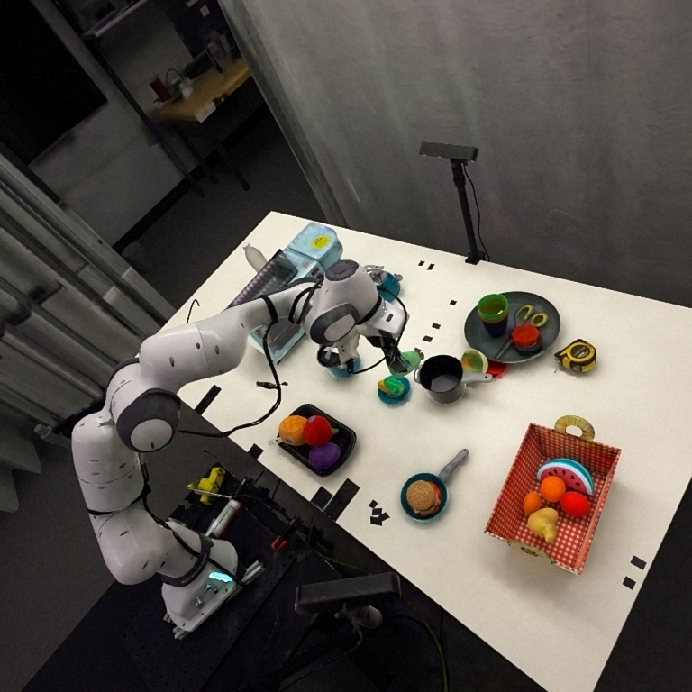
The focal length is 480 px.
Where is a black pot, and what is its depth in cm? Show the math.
Location: (438, 373)
Opposite edges: (440, 355), (462, 395)
Span in pixels = sqrt((462 - 440)^2 + (395 - 355)^2) = 46 px
Actual span: about 11.9 cm
Depth = focal length * actual span / span in pixels = 480 * 11.9 / 46 = 124.2 cm
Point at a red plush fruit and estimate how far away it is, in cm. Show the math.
Location: (315, 432)
Opposite edges: (302, 430), (332, 430)
Span in pixels = 332 - 302 = 30 px
Actual span: about 8.0 cm
Depth = focal length * actual span / span in pixels = 480 * 8.0 / 30 = 128.0 cm
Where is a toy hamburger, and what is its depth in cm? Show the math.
Location: (424, 503)
Opposite edges: (416, 482), (432, 513)
Span in pixels = sqrt((432 - 416)^2 + (513 - 482)^2) = 35 px
Actual span: about 8.1 cm
Depth = focal length * actual span / span in pixels = 480 * 8.1 / 35 = 111.1 cm
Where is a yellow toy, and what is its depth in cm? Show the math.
Location: (537, 522)
Opposite edges: (528, 523), (555, 526)
Span in pixels = sqrt((555 - 528)^2 + (526 - 523)^2) = 27 px
Actual span: about 5.5 cm
Depth = focal length * actual span / span in pixels = 480 * 5.5 / 27 = 97.8 cm
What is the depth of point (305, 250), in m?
1.600
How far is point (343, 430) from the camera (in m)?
1.347
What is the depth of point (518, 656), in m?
0.917
